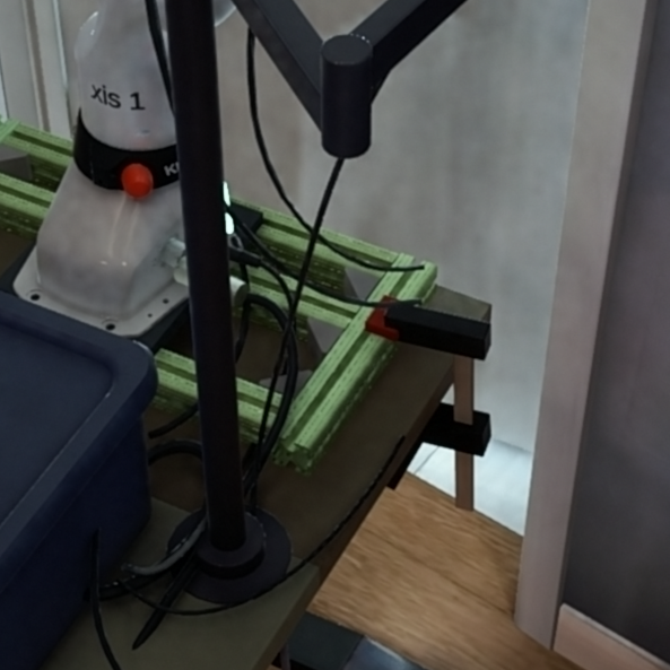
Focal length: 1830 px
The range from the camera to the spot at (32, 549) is 132 centimetres.
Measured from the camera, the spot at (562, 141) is 214 centimetres away.
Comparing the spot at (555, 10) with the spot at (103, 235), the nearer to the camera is the spot at (103, 235).
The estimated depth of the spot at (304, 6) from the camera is 217 centimetres.
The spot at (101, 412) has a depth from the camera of 138 centimetres.
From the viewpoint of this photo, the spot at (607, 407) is 200 centimetres away.
